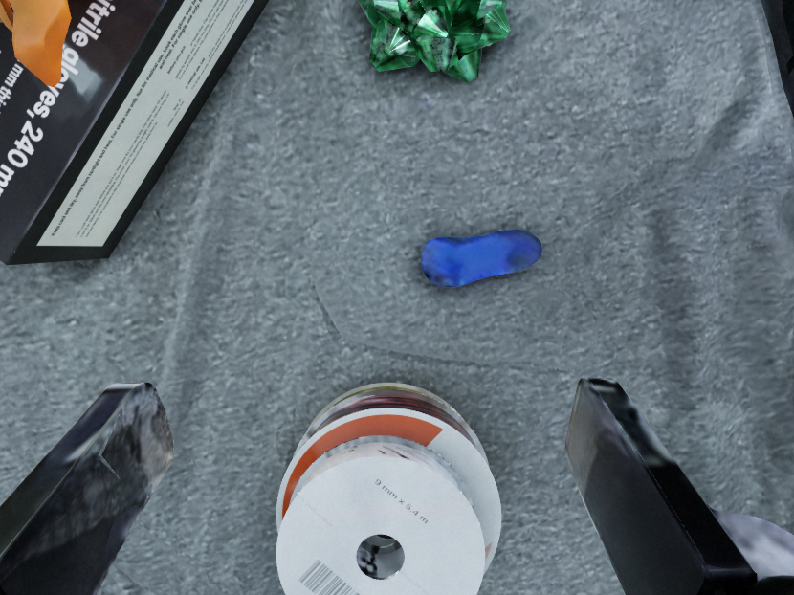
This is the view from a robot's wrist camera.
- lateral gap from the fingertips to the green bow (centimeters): 1.9 to the right
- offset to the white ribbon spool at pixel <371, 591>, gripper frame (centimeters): 0.4 to the left, then 12.1 down, then 2.2 forward
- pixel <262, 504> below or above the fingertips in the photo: below
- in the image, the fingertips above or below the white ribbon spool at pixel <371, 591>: above
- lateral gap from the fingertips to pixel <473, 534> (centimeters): 3.6 to the right
